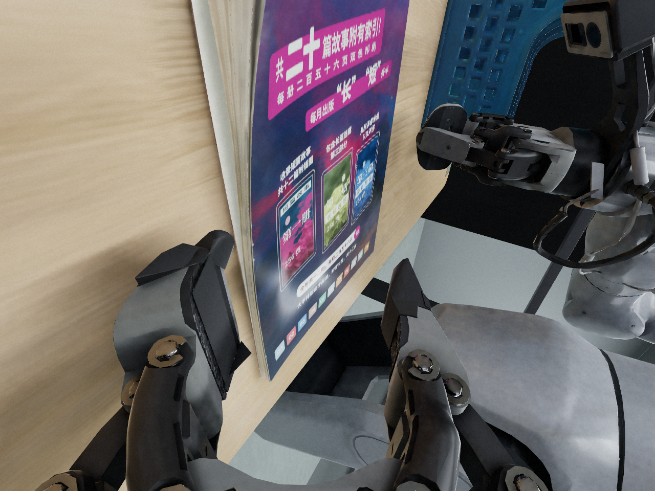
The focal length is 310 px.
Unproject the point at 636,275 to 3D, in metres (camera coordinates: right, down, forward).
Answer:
(0.345, 0.034, 0.346)

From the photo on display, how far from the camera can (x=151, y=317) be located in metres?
0.080

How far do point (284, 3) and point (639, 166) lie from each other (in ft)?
0.905

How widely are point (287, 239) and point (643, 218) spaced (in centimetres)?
32.1

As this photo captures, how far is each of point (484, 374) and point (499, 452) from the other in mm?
297

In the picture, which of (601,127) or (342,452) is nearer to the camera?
(601,127)

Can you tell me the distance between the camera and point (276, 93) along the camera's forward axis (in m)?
0.127

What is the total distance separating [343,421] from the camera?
411 millimetres

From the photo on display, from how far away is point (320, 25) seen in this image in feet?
0.477

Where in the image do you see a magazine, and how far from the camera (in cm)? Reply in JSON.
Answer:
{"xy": [284, 118], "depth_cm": 14.0}

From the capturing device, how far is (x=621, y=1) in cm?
17.9

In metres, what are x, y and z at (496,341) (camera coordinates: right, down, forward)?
(0.197, 0.112, 0.360)

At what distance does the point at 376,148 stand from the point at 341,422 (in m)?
0.355

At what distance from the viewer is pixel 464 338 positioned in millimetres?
372

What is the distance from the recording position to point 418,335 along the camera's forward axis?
0.098m

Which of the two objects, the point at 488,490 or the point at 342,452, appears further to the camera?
the point at 342,452

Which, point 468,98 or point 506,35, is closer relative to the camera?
point 506,35

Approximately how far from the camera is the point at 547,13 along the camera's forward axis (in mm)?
285
